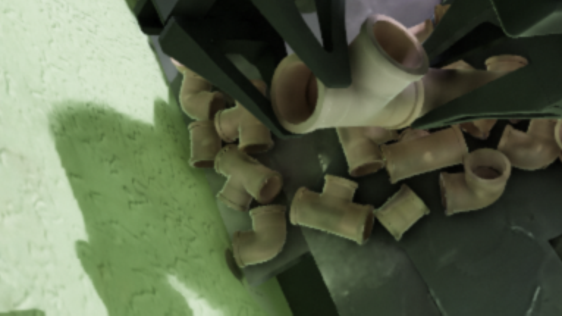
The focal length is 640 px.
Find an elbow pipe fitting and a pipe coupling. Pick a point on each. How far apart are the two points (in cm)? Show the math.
Elbow pipe fitting: at (487, 187), depth ≈ 51.9 cm
Pipe coupling: at (396, 213), depth ≈ 55.2 cm
Difference in the image plane ≈ 7.3 cm
Depth difference = 55.2 - 51.9 = 3.3 cm
Straight-line distance = √(difference in the image plane² + depth difference²) = √(7.3² + 3.3²) = 8.0 cm
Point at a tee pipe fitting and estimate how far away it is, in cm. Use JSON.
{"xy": [393, 102], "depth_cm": 29.7}
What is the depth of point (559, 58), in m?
0.269
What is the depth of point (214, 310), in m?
0.530
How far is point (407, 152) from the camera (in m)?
0.541
